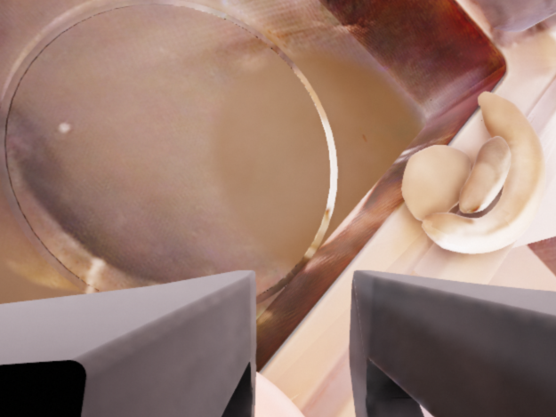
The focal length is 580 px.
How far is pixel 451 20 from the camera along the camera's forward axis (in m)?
0.44

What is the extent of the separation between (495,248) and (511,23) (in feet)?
0.62

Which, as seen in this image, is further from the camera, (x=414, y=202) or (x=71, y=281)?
(x=71, y=281)

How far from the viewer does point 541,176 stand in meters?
0.38

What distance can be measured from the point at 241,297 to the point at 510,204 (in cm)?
34.1

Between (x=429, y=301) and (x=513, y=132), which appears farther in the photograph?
(x=513, y=132)

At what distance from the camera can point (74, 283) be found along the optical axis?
1.250 feet

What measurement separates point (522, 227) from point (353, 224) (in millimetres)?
117

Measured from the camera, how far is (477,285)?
4.7 cm

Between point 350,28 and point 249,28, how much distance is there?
0.312 feet

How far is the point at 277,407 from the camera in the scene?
0.695 feet

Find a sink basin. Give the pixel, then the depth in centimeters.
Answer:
(429,28), 46.3 centimeters

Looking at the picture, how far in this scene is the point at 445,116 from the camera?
0.48 m

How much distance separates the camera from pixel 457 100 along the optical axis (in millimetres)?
484

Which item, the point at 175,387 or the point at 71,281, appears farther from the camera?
the point at 71,281

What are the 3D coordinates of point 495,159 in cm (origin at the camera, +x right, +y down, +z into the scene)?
(13.9, -3.1, 37.2)

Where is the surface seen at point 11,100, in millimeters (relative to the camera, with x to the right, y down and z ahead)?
(-181, -74, 392)

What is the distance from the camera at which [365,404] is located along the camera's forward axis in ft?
0.23
